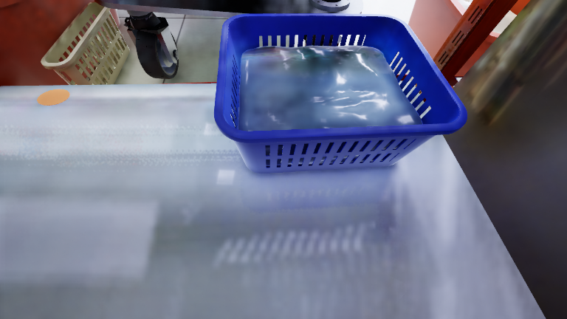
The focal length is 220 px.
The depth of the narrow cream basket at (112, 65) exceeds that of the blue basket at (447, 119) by 38 cm.
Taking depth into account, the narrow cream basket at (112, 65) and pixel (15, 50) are 20 cm apart.
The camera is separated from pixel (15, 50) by 48 cm.
